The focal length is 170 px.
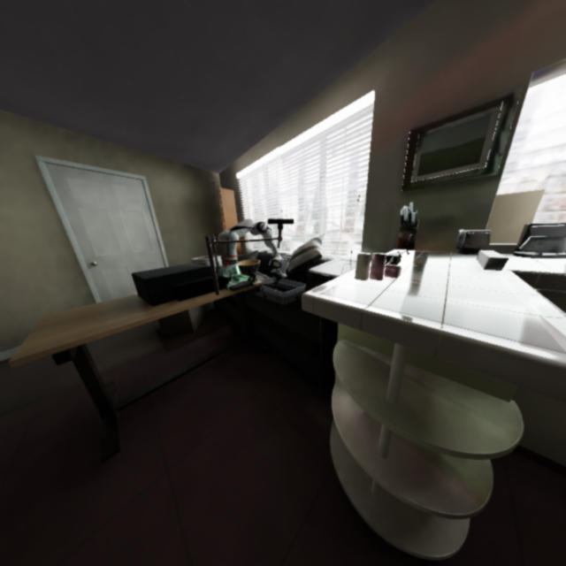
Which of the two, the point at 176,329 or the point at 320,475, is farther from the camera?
the point at 176,329

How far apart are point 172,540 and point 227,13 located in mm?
2691

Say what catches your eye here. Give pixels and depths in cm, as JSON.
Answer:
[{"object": "striped pillow", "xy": [309, 252], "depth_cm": 171.8}]

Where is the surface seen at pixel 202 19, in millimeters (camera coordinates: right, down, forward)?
(-496, -1631, 1035)

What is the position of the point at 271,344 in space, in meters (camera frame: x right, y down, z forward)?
(-0.110, 0.613, 1.665)

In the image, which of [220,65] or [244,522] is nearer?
[244,522]

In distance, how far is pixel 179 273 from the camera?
1.15 metres

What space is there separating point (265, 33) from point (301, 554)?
9.023ft

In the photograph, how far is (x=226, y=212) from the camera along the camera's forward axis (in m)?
3.05

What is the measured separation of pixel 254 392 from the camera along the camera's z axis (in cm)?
127.2

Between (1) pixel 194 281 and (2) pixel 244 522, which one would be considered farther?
(1) pixel 194 281

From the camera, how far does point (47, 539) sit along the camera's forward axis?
0.69m

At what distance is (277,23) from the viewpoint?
107.4 centimetres

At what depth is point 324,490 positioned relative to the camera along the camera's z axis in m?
0.78

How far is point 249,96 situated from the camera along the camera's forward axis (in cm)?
164.4

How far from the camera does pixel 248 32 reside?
3.651 ft

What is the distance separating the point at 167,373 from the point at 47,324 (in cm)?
86.3

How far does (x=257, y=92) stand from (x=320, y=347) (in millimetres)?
2360
